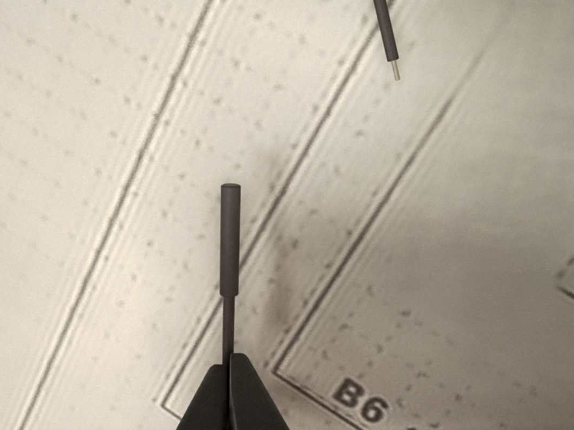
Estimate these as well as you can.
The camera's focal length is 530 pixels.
How far am I from the black wire at column 384, row 16, measured at the fingertips? Reply in plain English.
Answer: My estimate: 8.0 centimetres.
